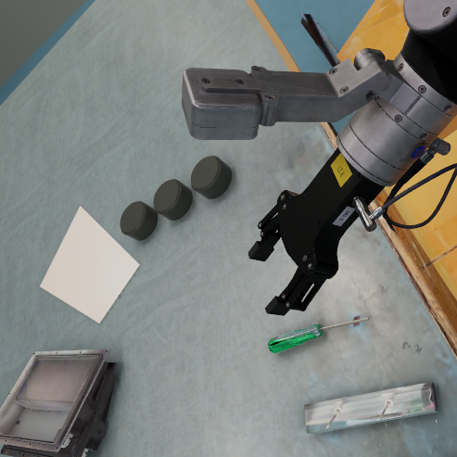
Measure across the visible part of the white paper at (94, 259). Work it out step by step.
Actual size ≈ 15.9 cm
Opposite edges: (67, 303), (109, 235)
Size in pixels = sqrt((109 - 67)^2 + (303 - 235)^2) = 80 px
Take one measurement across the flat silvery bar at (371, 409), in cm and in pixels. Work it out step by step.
Actual size ≈ 3.4 cm
Opposite edges: (368, 393), (374, 423)
Size in pixels = sqrt((374 - 368)^2 + (423 - 393)^2) = 31 px
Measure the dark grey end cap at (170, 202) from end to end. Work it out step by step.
Actual size ≈ 6.6 cm
Opposite edges: (163, 216), (182, 183)
Size in pixels = sqrt((182 - 163)^2 + (216 - 183)^2) = 38 px
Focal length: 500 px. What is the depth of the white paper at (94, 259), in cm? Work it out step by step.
Depth = focal length * actual size / size in pixels = 500 * 15.9 / 80 = 99.4 cm
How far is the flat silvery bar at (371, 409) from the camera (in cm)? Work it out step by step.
Depth = focal length * actual size / size in pixels = 500 * 3.4 / 31 = 54.8 cm
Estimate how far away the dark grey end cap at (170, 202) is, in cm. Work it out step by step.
Depth = focal length * actual size / size in pixels = 500 * 6.6 / 38 = 86.8 cm
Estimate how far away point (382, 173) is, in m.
0.357
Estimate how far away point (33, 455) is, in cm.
82.4
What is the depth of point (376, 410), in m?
0.568
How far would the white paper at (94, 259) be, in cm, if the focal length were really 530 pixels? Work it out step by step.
Depth = focal length * actual size / size in pixels = 530 * 15.9 / 80 = 105.3 cm
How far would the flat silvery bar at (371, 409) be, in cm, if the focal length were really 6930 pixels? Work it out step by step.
Depth = focal length * actual size / size in pixels = 6930 * 3.4 / 31 = 760.1 cm
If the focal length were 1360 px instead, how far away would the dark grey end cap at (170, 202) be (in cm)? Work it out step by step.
Depth = focal length * actual size / size in pixels = 1360 * 6.6 / 38 = 236.2 cm
